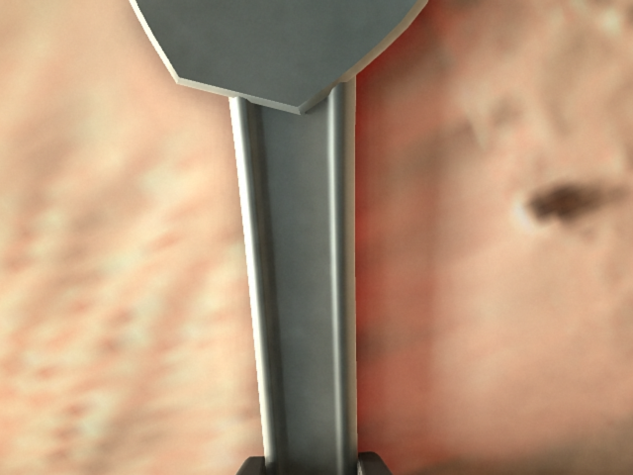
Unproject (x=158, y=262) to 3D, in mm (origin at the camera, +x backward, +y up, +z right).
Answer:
(-94, -4, -24)

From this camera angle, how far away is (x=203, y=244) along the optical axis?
3.61 inches

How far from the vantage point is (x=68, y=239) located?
94 millimetres

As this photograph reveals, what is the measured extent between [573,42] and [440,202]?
0.03 metres

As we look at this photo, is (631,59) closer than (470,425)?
Yes

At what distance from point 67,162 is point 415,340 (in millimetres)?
58

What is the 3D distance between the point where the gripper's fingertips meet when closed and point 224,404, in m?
0.02

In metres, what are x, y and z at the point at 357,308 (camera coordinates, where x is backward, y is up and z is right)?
(-0.093, -0.011, 0.006)

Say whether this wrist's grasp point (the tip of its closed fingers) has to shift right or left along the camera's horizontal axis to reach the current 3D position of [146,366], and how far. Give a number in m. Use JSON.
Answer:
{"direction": "left", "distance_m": 0.028}

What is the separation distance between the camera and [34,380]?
106mm

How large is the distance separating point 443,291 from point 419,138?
0.02m

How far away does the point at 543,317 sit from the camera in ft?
0.29

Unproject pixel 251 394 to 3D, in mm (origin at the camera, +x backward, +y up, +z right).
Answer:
(-102, -26, -11)

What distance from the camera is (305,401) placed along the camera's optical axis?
0.304ft

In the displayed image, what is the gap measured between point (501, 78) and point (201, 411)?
0.234 feet

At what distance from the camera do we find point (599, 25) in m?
0.07

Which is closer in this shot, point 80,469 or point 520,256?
point 520,256

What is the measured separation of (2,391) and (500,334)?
0.09 meters

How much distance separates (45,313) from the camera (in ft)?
0.33

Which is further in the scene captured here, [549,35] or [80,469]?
[80,469]

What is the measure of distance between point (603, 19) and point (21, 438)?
0.380ft

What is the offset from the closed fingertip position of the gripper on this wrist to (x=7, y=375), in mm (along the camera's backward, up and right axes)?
(-3, 17, -53)

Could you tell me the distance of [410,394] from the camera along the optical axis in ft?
0.32

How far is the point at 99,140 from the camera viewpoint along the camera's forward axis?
0.286 feet
